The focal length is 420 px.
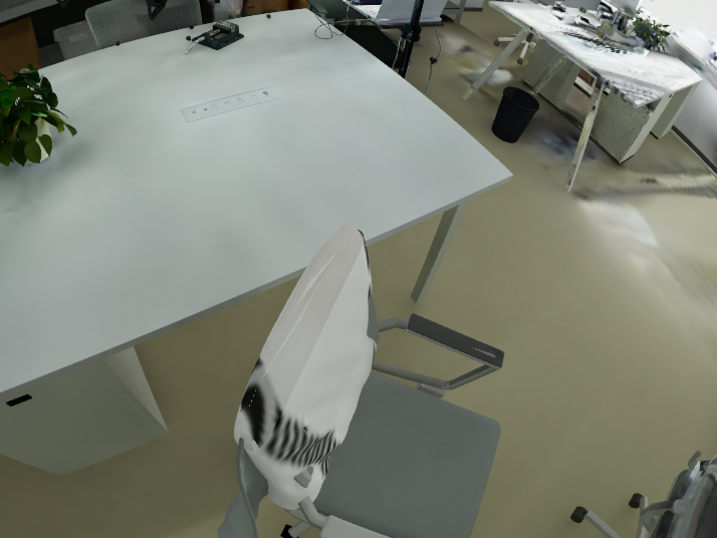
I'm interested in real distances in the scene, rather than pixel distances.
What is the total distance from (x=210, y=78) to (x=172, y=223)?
23.49 inches

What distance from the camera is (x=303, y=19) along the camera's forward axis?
4.976 feet

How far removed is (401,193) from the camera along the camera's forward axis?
3.321 ft

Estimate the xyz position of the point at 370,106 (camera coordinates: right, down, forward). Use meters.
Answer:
(0.043, -0.484, 1.204)

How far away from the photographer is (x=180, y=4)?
129.8 cm

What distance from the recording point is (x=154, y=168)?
0.906 m

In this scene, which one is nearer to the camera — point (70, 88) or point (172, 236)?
point (172, 236)

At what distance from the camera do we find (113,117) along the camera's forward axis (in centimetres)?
98.3

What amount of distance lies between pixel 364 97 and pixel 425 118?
0.199 meters

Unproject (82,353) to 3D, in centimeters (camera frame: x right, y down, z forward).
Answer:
(-48.5, 16.1, 63.0)

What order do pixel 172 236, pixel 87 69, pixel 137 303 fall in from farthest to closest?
pixel 87 69 → pixel 172 236 → pixel 137 303

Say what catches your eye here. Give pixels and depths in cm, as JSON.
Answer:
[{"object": "bench vise", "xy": [219, 37], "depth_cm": 127.5}, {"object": "flat white strip", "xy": [207, 110], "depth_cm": 105.8}]

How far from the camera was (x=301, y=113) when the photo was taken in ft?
3.682

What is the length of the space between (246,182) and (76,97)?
68.0cm

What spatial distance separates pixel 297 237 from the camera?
875 mm

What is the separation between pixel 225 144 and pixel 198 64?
443 mm

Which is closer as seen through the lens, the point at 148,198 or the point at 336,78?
the point at 148,198

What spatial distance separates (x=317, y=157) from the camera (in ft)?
3.376
